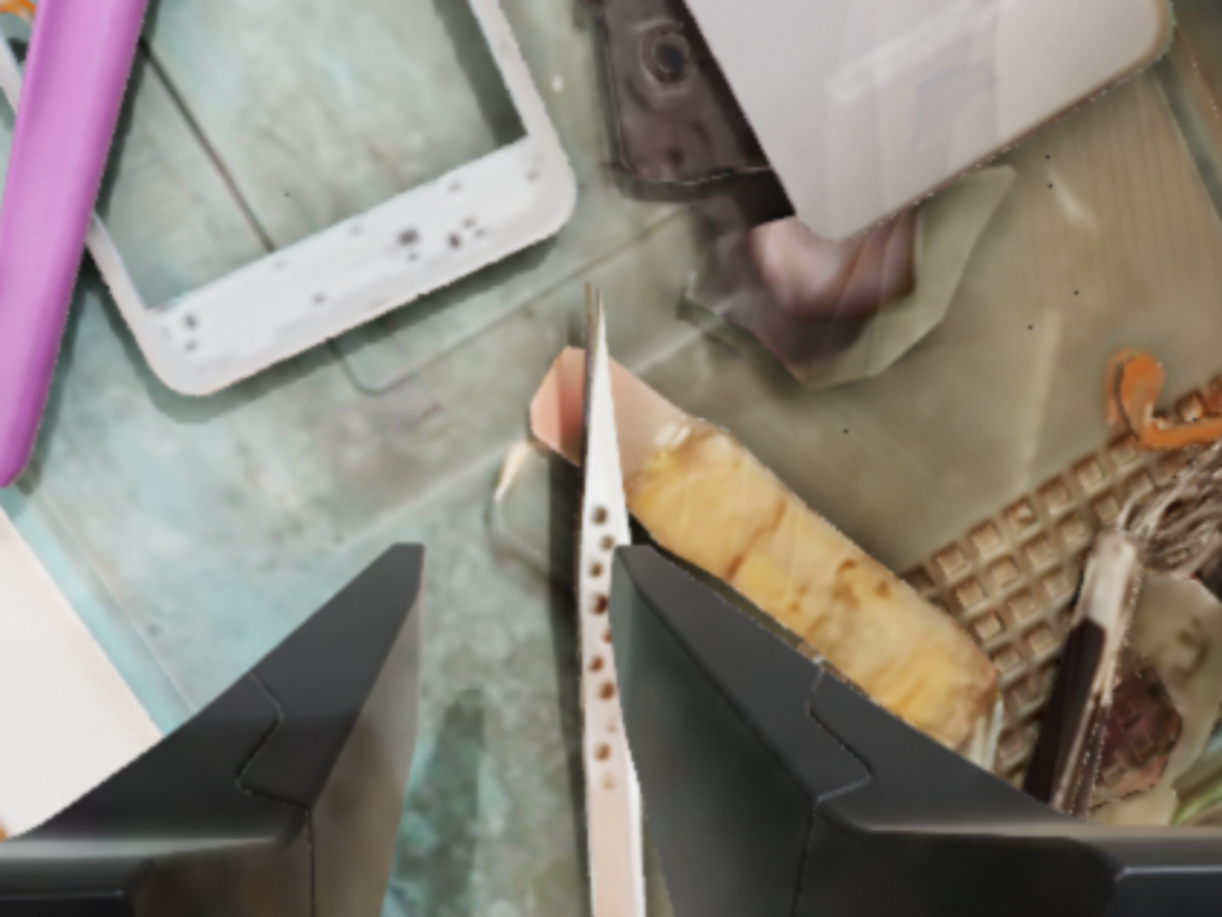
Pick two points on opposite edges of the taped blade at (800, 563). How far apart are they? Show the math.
Real size ~ 1.9 cm
Edges: (766, 611), (829, 523)
Size in the image = sqrt((829 - 766)**2 + (611 - 523)**2) = 108 px
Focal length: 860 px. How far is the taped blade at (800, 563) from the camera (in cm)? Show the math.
Depth = focal length * real size / size in the image = 860 * 1.9 / 108 = 15.1 cm
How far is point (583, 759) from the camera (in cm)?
15.3
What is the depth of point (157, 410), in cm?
14.4
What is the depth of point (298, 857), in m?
0.052
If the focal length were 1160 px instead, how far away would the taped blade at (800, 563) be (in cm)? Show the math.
Depth = focal length * real size / size in the image = 1160 * 1.9 / 108 = 20.4 cm
